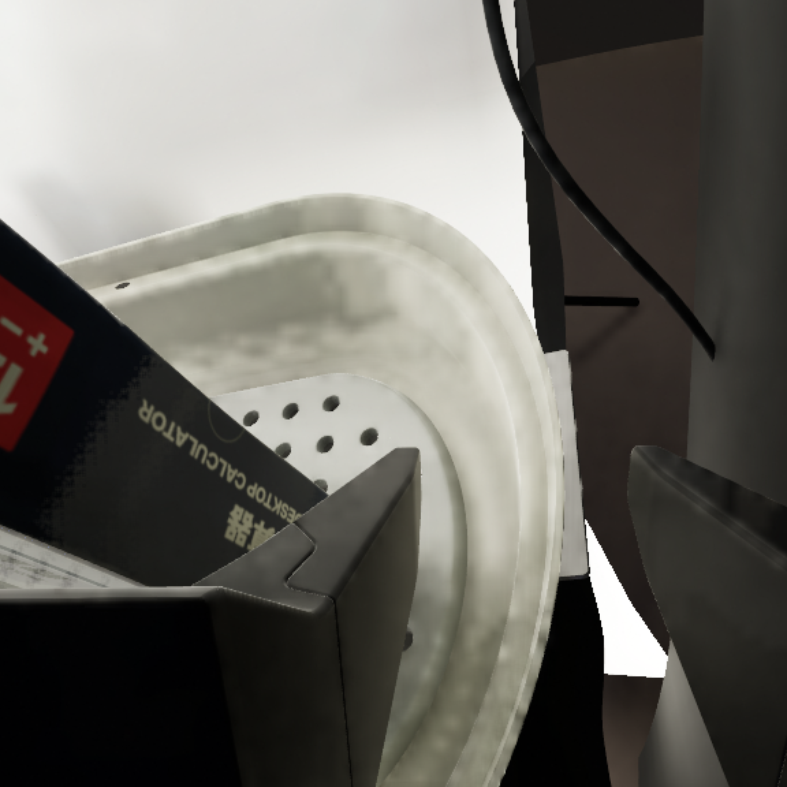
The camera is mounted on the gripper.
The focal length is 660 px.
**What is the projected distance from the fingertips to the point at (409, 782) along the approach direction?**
Something like 11 millimetres.

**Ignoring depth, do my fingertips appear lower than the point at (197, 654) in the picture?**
No.

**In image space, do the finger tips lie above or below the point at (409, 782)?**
The finger tips appear above the point at (409, 782) in the camera image.

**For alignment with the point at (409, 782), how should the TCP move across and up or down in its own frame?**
It's 24 millimetres to the left and 88 millimetres down.

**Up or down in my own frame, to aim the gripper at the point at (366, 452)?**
Shift down.

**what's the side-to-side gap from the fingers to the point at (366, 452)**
40 millimetres to the left, roughly.

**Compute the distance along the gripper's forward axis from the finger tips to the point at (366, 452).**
Roughly 86 millimetres ahead of the tips.

